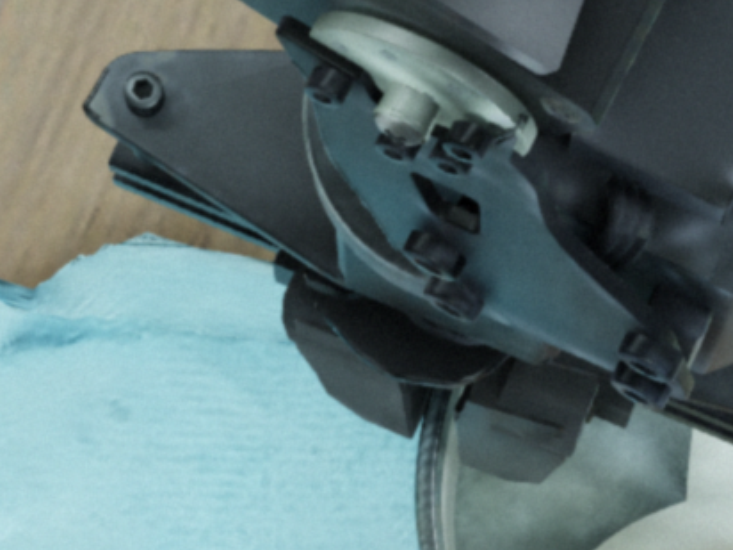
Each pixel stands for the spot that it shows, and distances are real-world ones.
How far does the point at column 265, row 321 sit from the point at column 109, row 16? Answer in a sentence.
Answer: The point at column 109, row 16 and the point at column 265, row 321 are 6.6 cm apart.
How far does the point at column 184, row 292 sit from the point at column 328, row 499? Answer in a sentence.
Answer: The point at column 328, row 499 and the point at column 184, row 292 are 4.2 cm apart.
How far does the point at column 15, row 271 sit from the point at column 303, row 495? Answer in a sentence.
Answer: The point at column 303, row 495 and the point at column 15, row 271 are 6.7 cm apart.
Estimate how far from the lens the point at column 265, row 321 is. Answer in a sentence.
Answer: Seen from the camera, the point at column 265, row 321 lies at a depth of 51.6 cm.
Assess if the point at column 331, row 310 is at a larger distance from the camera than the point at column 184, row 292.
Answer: nope
